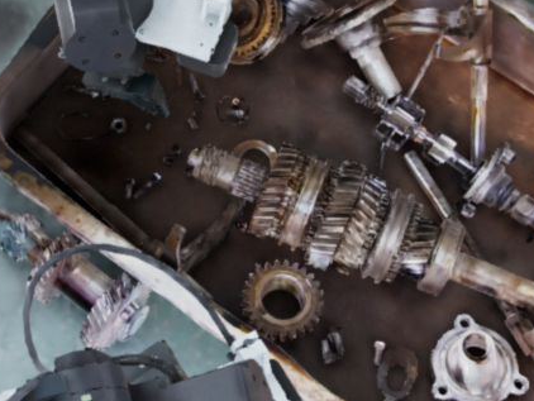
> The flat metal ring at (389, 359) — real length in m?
0.05 m
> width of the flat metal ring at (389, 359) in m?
0.04 m
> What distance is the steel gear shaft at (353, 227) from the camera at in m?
1.46 m
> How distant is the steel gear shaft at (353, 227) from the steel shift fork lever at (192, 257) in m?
0.16 m
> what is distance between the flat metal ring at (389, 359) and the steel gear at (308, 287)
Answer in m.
0.10 m
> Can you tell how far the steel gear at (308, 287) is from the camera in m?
1.49 m
